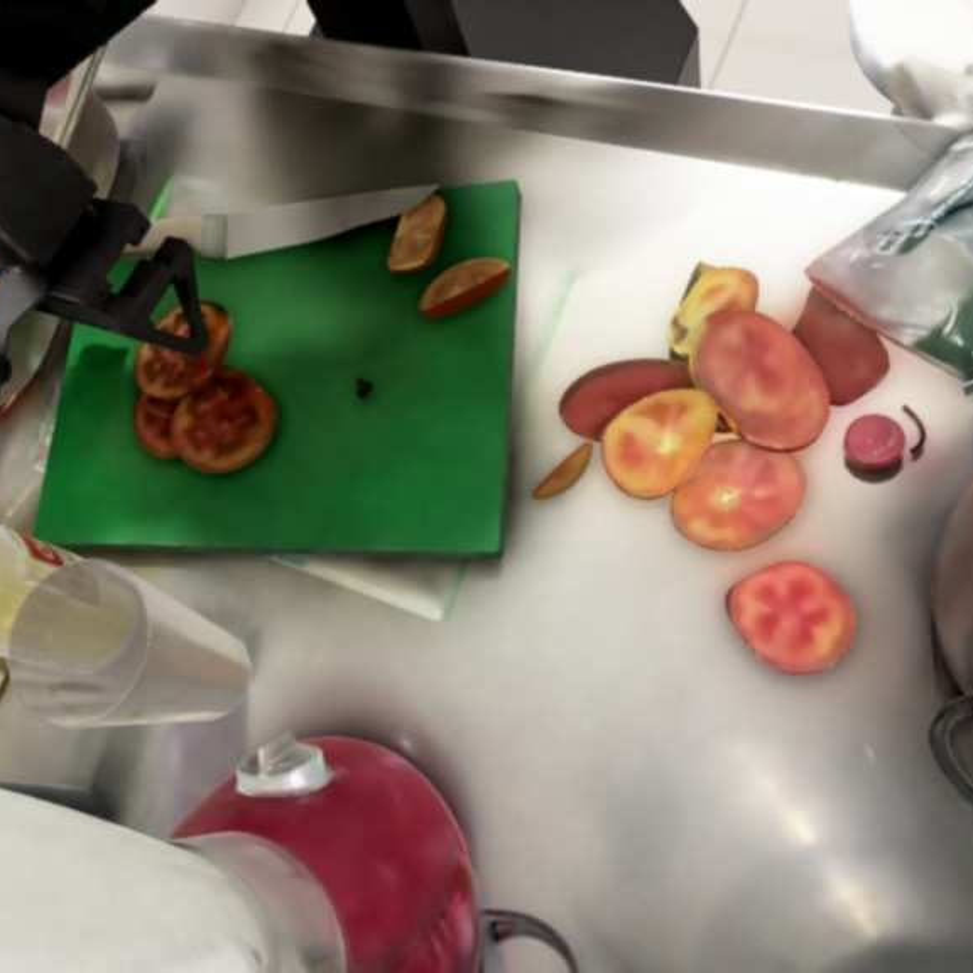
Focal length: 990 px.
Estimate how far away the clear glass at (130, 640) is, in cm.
59.2
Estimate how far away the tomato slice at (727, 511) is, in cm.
54.9
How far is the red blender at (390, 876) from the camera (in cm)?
49.7
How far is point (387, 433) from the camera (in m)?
0.621
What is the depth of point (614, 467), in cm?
57.5
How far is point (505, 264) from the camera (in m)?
0.613
